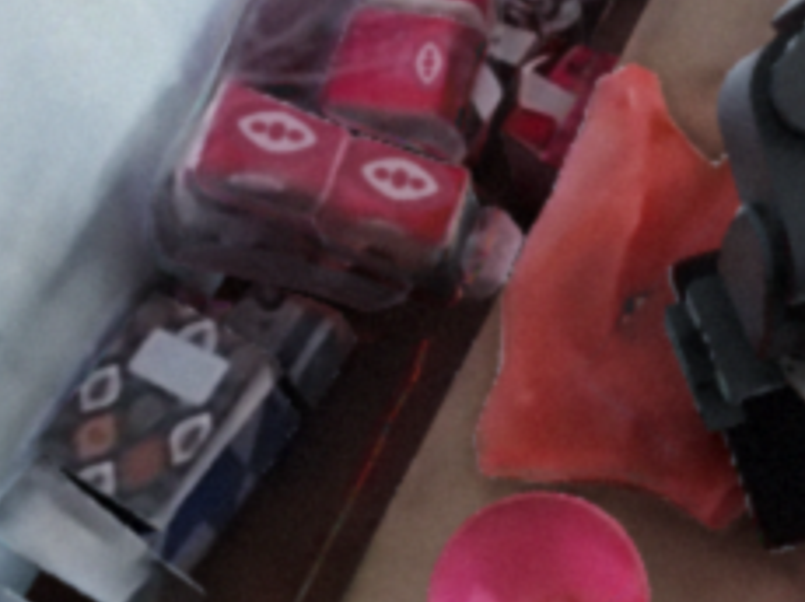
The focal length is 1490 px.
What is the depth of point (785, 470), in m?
0.795
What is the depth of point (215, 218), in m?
1.121
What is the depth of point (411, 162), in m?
1.119
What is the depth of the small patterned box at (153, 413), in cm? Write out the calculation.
True size ≈ 15.2 cm
Opposite edges: (96, 489), (222, 325)
Apparent size = √((222 - 96)² + (489 - 325)²) = 207 px
Depth = focal length × true size / apparent size = 1490 × 15.2 / 207 = 109.4 cm
